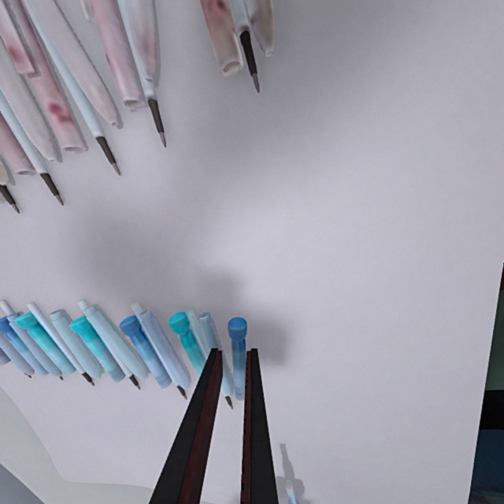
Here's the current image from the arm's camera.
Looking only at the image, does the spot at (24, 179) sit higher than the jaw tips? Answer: yes
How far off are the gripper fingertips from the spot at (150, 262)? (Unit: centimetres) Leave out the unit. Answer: 9.4
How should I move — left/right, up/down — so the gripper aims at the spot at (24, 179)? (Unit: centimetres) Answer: 14.7 left, 12.7 up
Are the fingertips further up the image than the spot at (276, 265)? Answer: no
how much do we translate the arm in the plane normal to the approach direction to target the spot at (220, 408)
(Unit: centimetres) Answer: 1.8 left, 8.0 down
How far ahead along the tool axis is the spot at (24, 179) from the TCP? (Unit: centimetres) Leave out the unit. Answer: 2.5
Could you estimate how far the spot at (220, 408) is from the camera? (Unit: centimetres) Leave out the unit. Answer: 17.6
